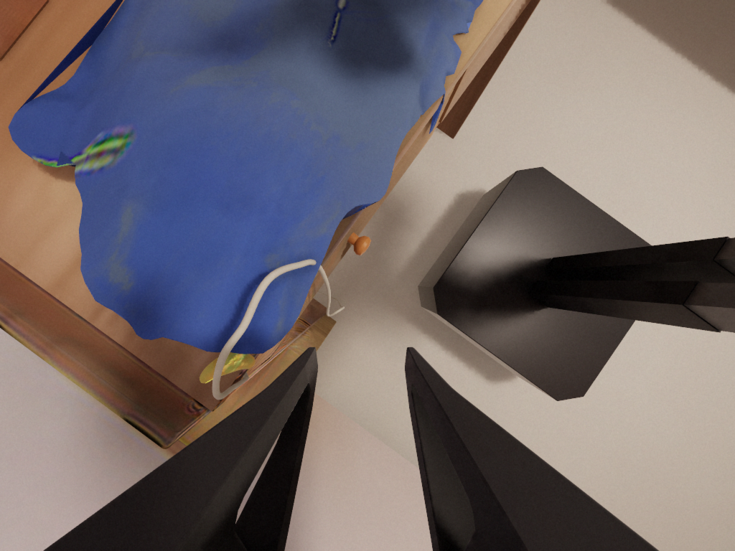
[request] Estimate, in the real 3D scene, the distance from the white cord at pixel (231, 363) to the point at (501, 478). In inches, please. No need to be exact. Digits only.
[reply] 7
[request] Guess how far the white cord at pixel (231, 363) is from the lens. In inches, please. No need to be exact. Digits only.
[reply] 6
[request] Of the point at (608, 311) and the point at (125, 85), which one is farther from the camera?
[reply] point at (608, 311)
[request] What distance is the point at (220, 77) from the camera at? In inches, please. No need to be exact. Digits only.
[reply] 7
